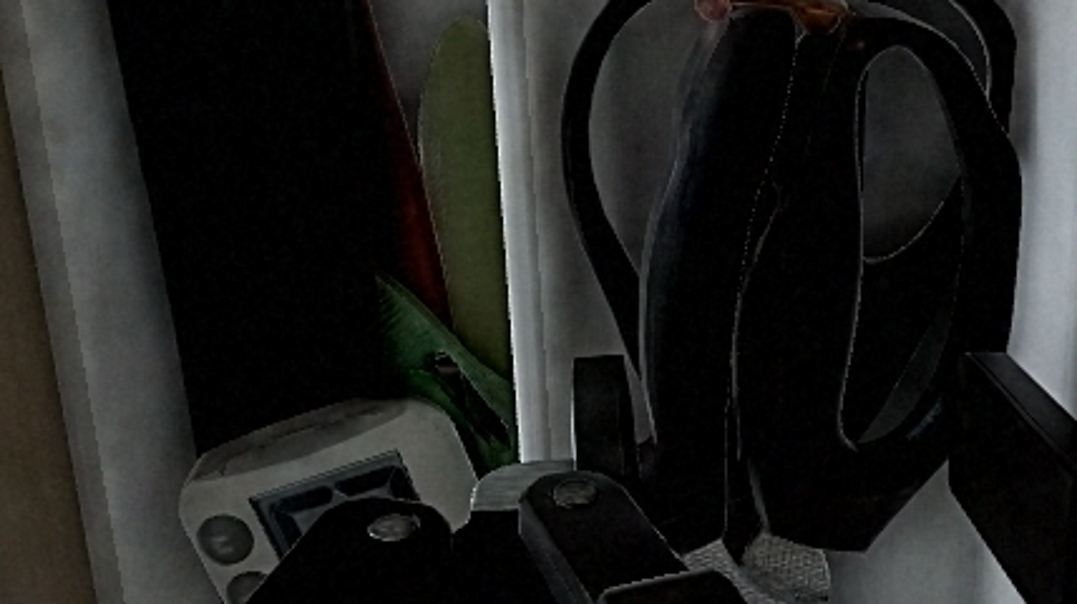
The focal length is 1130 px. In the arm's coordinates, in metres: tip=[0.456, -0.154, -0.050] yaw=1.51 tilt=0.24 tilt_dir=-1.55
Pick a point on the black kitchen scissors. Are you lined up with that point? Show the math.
Black kitchen scissors: pixel (806, 343)
Where the gripper would land: (794, 314)
Offset right in the image ≈ 0.002 m
Offset up in the image ≈ -0.006 m
Image right, in the arm's axes = (cos(yaw), sin(yaw)) = (cos(1.51), sin(1.51)) = (0.061, 0.998)
Image up, in the arm's axes = (-sin(yaw), cos(yaw)) = (-0.998, 0.061)
Move = offset right * image right + offset up * image up = 0.002 * (0.061, 0.998) + (-0.006) * (-0.998, 0.061) = (0.006, 0.002) m
Goal = tip + move = (0.456, -0.154) + (0.006, 0.002) = (0.462, -0.152) m
Distance to move = sqrt(0.006^2 + 0.002^2) = 0.006 m
Lined up (within 0.02 m)? 0.006 < 0.02, so yes
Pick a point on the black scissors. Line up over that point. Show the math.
Black scissors: pixel (585, 210)
Where the gripper would land: (794, 314)
Offset right in the image ≈ -0.037 m
Offset up in the image ≈ 0.018 m
Image right, in the arm's axes = (cos(yaw), sin(yaw)) = (cos(1.51), sin(1.51)) = (0.061, 0.998)
Image up, in the arm's axes = (-sin(yaw), cos(yaw)) = (-0.998, 0.061)
Move = offset right * image right + offset up * image up = -0.037 * (0.061, 0.998) + 0.018 * (-0.998, 0.061) = (-0.020, -0.036) m
Goal = tip + move = (0.456, -0.154) + (-0.020, -0.036) = (0.436, -0.190) m
Distance to move = sqrt((-0.020)^2 + (-0.036)^2) = 0.041 m
Lined up before the move (within 0.02 m)? 0.041 >= 0.02, so no
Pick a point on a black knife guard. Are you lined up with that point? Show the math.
Black knife guard: pixel (207, 101)
Where the gripper would land: (794, 314)
Offset right in the image ≈ -0.117 m
Offset up in the image ≈ 0.033 m
Image right, in the arm's axes = (cos(yaw), sin(yaw)) = (cos(1.51), sin(1.51)) = (0.061, 0.998)
Image up, in the arm's axes = (-sin(yaw), cos(yaw)) = (-0.998, 0.061)
Move = offset right * image right + offset up * image up = -0.117 * (0.061, 0.998) + 0.033 * (-0.998, 0.061) = (-0.040, -0.115) m
Goal = tip + move = (0.456, -0.154) + (-0.040, -0.115) = (0.416, -0.269) m
Distance to move = sqrt((-0.040)^2 + (-0.115)^2) = 0.122 m
Lined up (within 0.02 m)? 0.122 >= 0.02, so no
